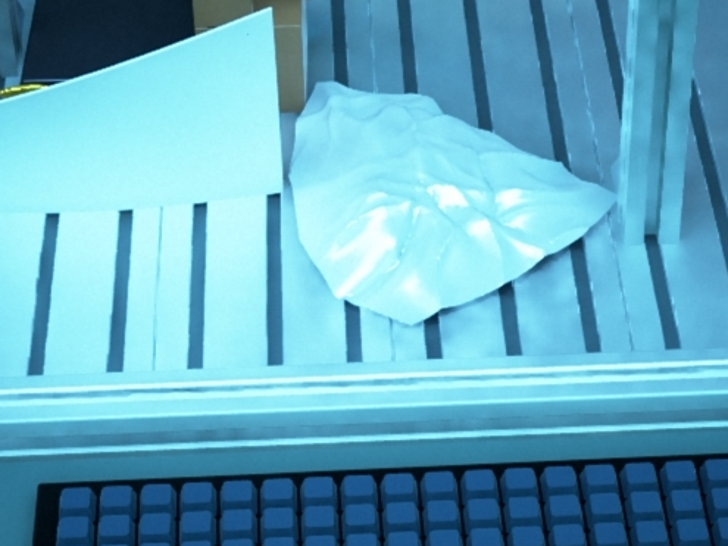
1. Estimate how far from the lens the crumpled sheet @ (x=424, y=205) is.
1.23 m
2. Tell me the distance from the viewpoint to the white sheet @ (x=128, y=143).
1.24 m
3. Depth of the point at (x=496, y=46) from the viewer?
1.39 m
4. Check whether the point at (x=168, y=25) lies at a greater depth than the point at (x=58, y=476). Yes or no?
yes
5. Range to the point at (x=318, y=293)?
1.22 m
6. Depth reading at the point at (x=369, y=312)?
1.20 m
